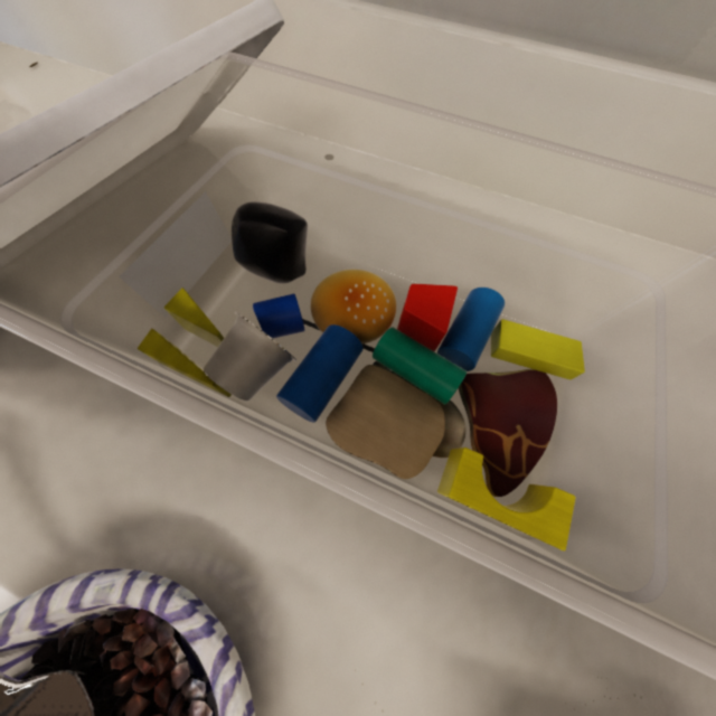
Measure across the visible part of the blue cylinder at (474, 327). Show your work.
Actual size ≈ 2.8 cm
Endpoints: (455, 318), (490, 335)
Size in the image = sqrt((490 - 455)^2 + (335 - 318)^2) = 39 px
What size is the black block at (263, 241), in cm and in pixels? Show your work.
Actual size ≈ 5.5 cm
Endpoints: (231, 241), (306, 243)
Size in the image = sqrt((306 - 231)^2 + (243 - 241)^2) = 75 px
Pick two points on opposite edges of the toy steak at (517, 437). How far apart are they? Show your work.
Actual size ≈ 7.1 cm
Endpoints: (503, 372), (526, 477)
Size in the image = sqrt((526 - 503)^2 + (477 - 372)^2) = 107 px
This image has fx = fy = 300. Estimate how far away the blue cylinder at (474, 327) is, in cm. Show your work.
Distance = focal length * actual size / size in the image = 300 * 2.8 / 39 = 21.5 cm
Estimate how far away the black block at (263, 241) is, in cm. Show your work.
Distance = focal length * actual size / size in the image = 300 * 5.5 / 75 = 22.0 cm
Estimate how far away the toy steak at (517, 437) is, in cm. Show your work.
Distance = focal length * actual size / size in the image = 300 * 7.1 / 107 = 19.9 cm
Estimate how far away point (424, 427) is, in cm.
19.7
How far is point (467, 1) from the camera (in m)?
0.23
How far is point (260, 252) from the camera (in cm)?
21.5
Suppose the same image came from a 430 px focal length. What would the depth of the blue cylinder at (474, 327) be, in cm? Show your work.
Distance = focal length * actual size / size in the image = 430 * 2.8 / 39 = 30.9 cm
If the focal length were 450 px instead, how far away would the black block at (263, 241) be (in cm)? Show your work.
Distance = focal length * actual size / size in the image = 450 * 5.5 / 75 = 33.0 cm
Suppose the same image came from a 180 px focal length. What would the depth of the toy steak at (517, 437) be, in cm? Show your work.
Distance = focal length * actual size / size in the image = 180 * 7.1 / 107 = 11.9 cm
